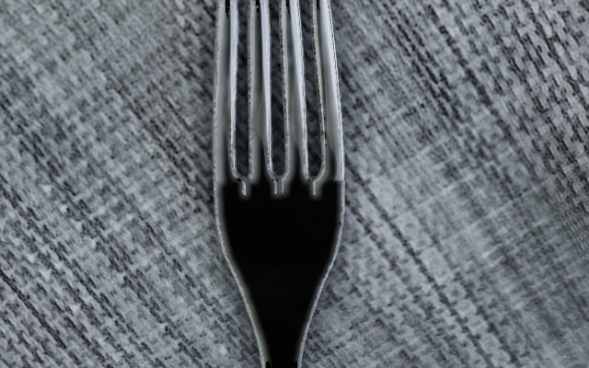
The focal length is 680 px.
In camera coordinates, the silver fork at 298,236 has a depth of 13 cm.
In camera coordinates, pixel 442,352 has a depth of 13 cm.
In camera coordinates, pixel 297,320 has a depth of 12 cm.
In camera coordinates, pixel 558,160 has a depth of 12 cm.
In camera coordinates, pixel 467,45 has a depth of 12 cm.
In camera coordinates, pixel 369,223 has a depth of 13 cm.
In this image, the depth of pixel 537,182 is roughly 12 cm.
